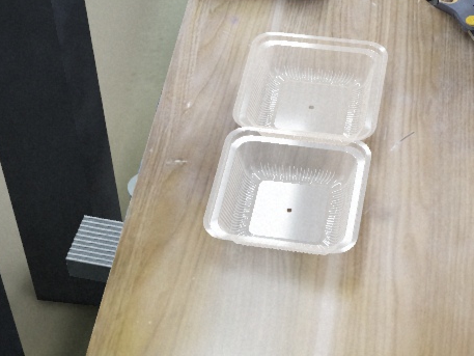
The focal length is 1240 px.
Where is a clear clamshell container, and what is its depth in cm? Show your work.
Pixel: (278, 125)
Edge pixels: (232, 130), (371, 153)
Span in pixels = sqrt((371 - 232)^2 + (153 - 130)^2) = 141 px
Physical span ≈ 14.7 cm
Depth = focal length * physical span / span in pixels = 1240 * 14.7 / 141 = 129.3 cm
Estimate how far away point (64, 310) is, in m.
2.276
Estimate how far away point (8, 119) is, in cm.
193.5
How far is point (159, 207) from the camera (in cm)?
129.5
